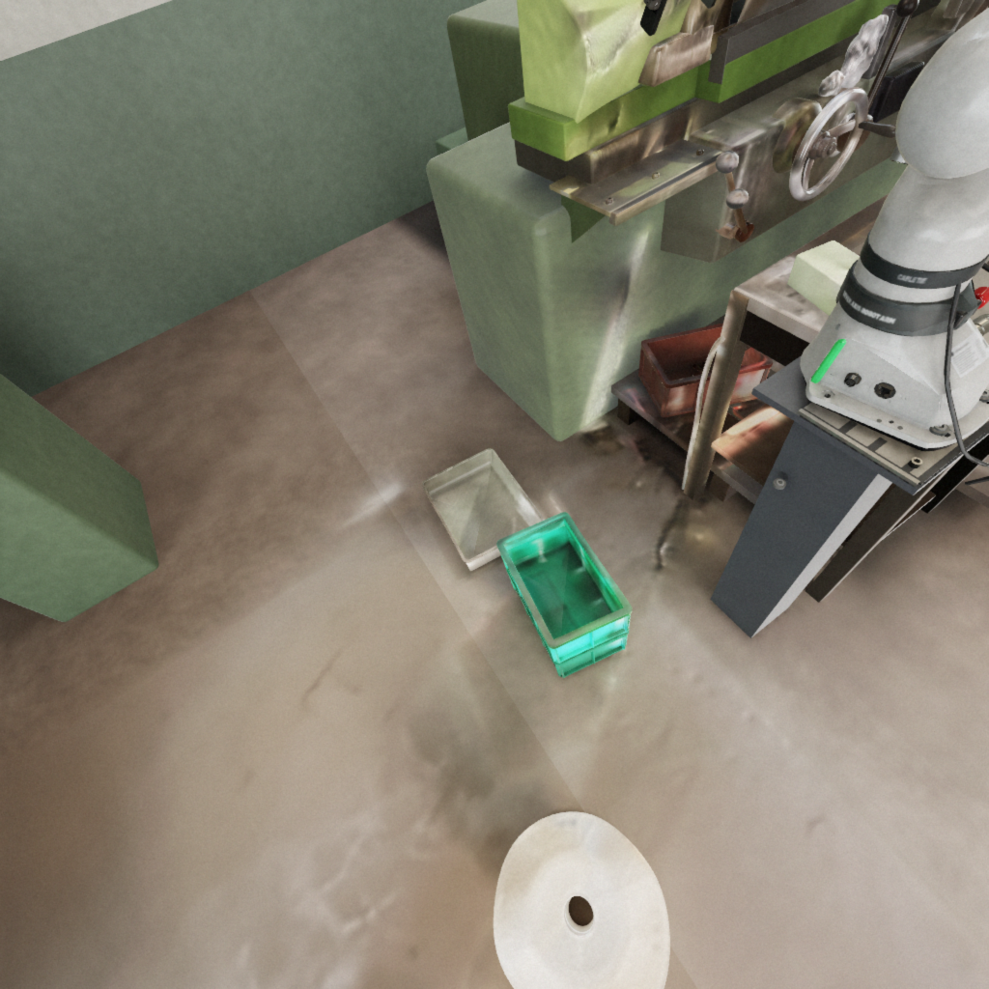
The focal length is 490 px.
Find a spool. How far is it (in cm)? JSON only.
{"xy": [622, 941], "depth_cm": 85.9}
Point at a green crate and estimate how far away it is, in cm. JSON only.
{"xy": [551, 579], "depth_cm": 129.2}
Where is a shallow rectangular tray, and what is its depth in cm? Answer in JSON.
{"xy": [493, 504], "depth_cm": 163.4}
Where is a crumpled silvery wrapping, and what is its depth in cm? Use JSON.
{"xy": [857, 57], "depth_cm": 105.5}
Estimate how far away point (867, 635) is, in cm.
122.2
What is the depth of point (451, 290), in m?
2.395
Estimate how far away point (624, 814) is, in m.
1.103
